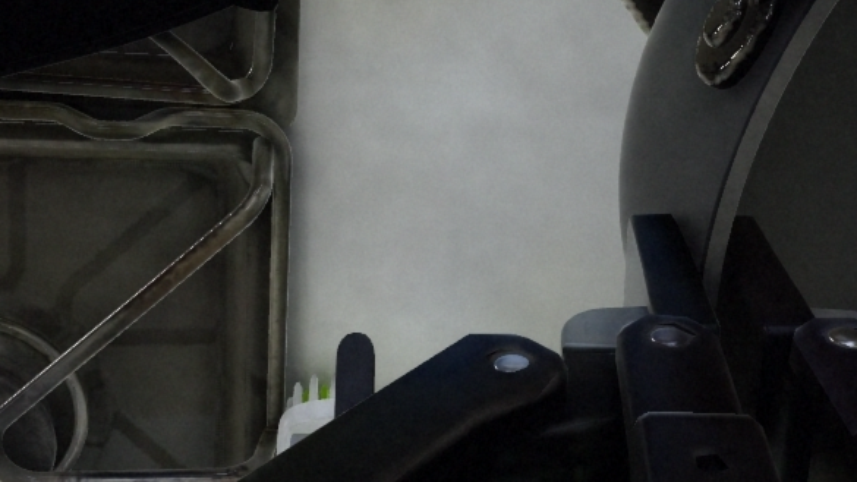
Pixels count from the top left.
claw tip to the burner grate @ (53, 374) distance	24 centimeters
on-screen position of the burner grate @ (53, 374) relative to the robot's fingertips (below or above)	below
